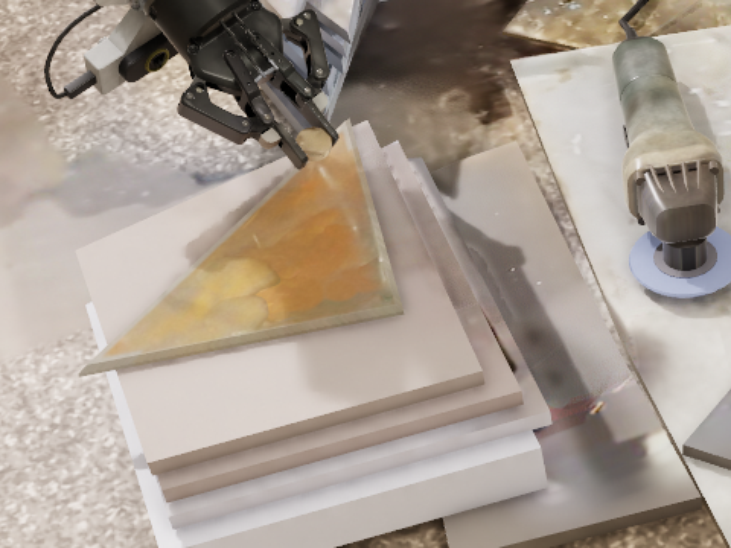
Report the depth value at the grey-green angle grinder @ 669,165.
2.24 metres
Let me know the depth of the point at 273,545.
2.10 metres
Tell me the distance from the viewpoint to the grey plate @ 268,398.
2.08 metres
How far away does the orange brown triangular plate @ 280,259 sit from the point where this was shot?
2.16 metres
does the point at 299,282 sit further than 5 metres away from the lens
no
